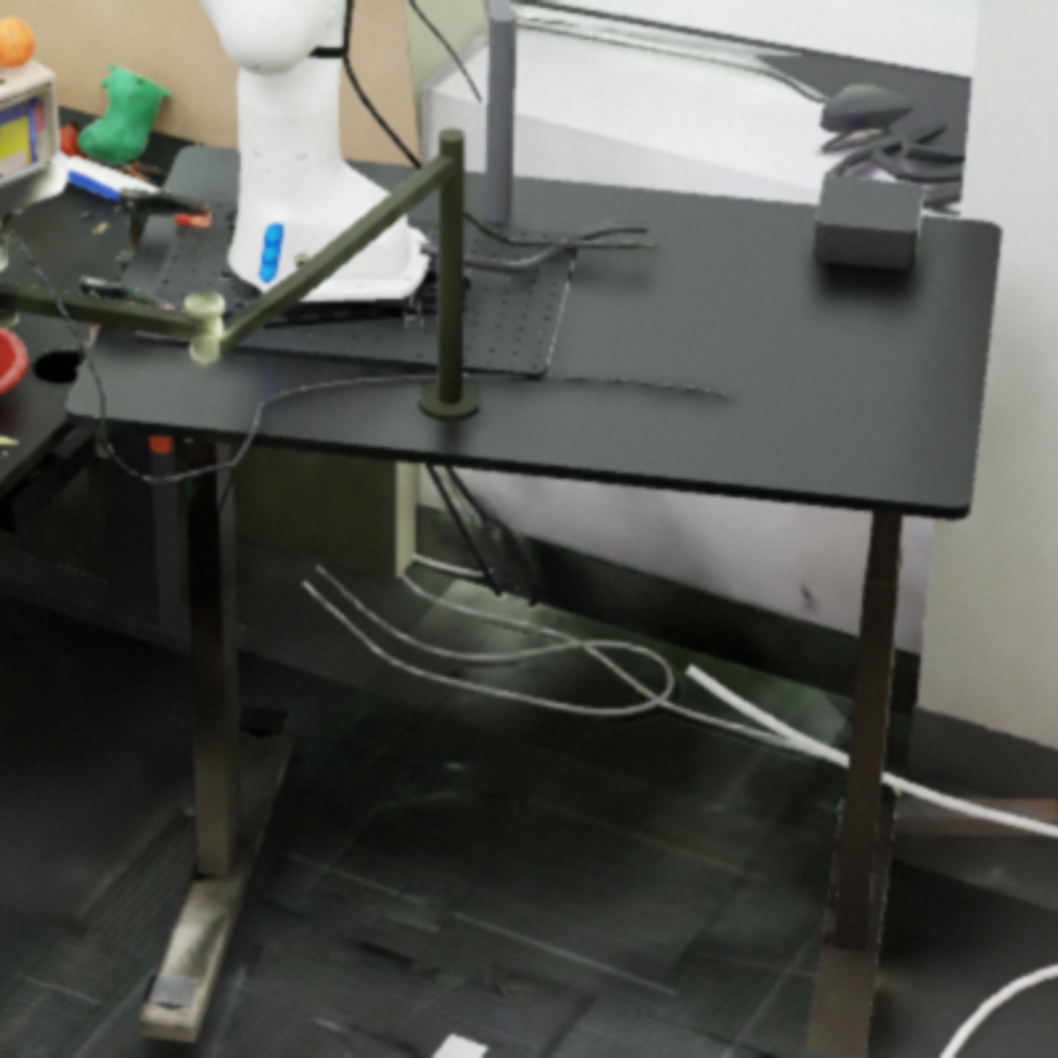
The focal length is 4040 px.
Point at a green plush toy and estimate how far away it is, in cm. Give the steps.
Position in the image: (125, 107)
Endpoints: (105, 161), (141, 77)
Apparent size = sqrt((141 - 105)^2 + (161 - 77)^2) = 91 px
Actual size ≈ 11.6 cm
Distance from the camera = focal length * actual size / apparent size = 4040 * 11.6 / 91 = 515.0 cm
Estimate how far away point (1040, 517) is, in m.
5.027
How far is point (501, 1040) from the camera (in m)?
4.899
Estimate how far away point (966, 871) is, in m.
5.170
